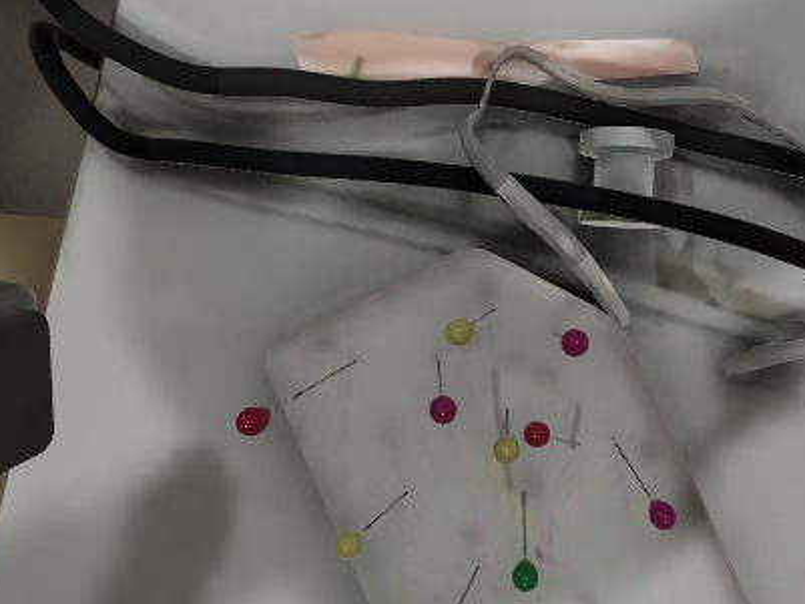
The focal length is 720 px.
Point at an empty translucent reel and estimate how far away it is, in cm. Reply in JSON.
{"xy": [613, 167], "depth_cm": 16.6}
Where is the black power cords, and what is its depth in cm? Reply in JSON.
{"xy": [163, 71], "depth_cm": 15.9}
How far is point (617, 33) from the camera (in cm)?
17.7
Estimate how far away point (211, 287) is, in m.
0.183
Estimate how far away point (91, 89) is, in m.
0.532
